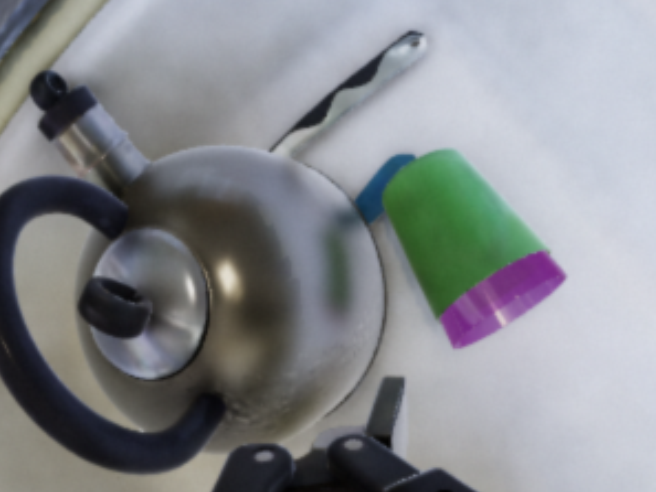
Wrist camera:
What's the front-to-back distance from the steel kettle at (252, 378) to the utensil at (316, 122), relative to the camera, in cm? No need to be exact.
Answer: Roughly 12 cm.
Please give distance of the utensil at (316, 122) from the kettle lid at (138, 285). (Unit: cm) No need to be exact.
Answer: Roughly 18 cm.
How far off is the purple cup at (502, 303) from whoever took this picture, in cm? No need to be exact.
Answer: Roughly 25 cm.
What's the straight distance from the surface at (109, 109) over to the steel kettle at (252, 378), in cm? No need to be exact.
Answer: Roughly 19 cm.
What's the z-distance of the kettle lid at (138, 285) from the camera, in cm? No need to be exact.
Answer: Roughly 25 cm.
